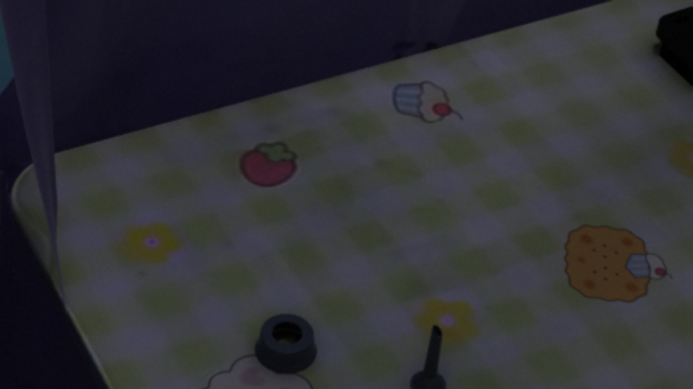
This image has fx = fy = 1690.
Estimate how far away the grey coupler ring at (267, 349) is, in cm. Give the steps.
Physical size ≈ 3.6 cm
Edge pixels: (286, 313), (286, 373)
Size in pixels = 373 - 313 = 60 px
Distance from the camera = focal length × physical size / size in pixels = 1690 × 3.6 / 60 = 101.4 cm
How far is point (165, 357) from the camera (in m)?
0.971
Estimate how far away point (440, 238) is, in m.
1.048
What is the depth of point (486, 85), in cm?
115.1
